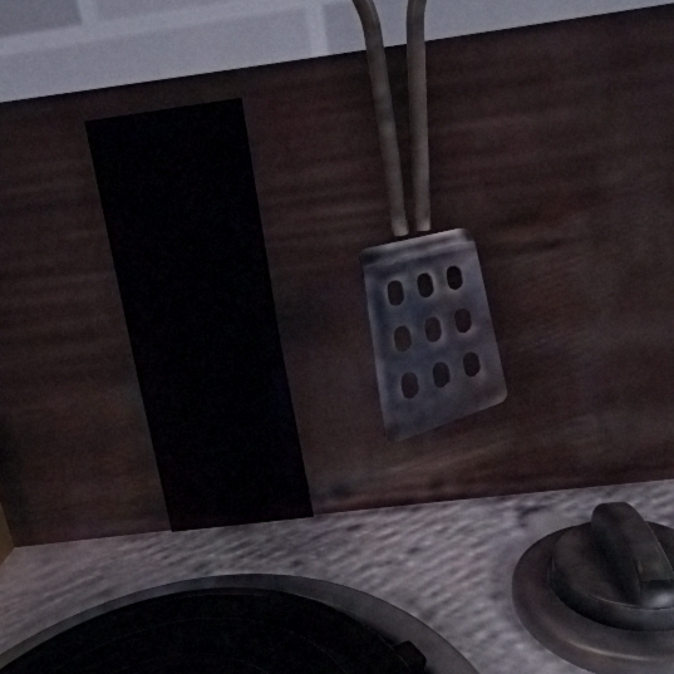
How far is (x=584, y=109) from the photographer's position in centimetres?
18.5

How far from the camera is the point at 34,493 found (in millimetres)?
222

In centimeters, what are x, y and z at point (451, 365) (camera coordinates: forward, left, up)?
(15.3, -2.5, -0.6)

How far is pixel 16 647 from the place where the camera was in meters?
0.16

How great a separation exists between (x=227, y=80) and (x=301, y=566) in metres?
0.14

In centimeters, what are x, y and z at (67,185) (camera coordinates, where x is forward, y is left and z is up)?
(19.2, 7.5, 4.2)

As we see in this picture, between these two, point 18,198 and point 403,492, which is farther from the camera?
point 403,492

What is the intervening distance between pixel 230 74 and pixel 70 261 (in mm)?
70

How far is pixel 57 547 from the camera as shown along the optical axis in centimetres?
22.5

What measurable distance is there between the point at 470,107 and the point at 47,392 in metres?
0.15

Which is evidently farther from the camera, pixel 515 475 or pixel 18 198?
pixel 515 475

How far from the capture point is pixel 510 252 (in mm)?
197

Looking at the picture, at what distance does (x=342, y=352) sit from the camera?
0.678ft

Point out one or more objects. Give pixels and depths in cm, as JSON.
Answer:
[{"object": "stove knob", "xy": [640, 583], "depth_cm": 15.2}, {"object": "grey hanging slotted turner", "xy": [449, 345], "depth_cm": 15.3}]

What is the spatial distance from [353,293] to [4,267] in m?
0.10

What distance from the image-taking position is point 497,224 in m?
0.19

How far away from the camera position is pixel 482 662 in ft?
0.52

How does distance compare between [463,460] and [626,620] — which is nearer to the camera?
[626,620]
